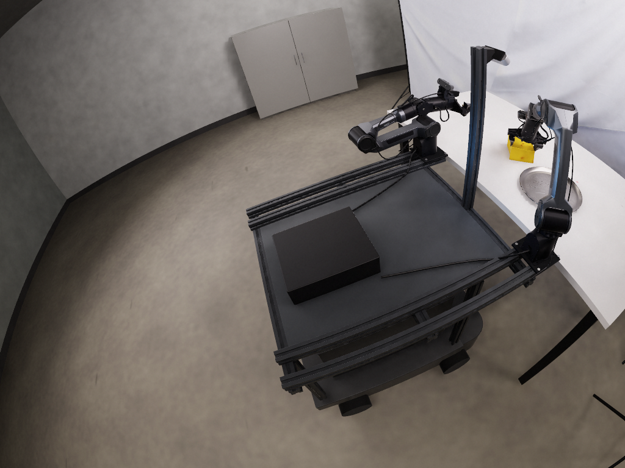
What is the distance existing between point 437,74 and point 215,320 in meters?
2.672

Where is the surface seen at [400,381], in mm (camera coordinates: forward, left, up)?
(1158, -383, -645)

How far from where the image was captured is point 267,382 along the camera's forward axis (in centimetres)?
138.0

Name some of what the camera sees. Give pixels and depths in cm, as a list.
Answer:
- storage box (332, 236): 85.5 cm

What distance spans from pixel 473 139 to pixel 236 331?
5.004 ft

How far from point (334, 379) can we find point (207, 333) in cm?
92.2

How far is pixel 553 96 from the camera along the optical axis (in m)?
1.163

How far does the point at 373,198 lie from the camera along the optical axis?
3.386 ft

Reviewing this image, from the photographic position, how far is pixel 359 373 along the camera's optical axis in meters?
1.083

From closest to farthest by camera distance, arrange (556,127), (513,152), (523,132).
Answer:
(556,127)
(523,132)
(513,152)

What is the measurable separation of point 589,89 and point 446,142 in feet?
3.061

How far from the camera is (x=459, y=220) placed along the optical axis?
34.23 inches

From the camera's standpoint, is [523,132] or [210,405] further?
[210,405]

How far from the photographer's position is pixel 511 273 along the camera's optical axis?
4.733ft

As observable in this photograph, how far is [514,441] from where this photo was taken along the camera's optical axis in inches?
34.15

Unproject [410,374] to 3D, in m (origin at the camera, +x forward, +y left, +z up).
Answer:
(1.060, -0.392, -0.563)

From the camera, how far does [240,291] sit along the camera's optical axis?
183.4 centimetres

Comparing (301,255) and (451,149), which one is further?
(451,149)
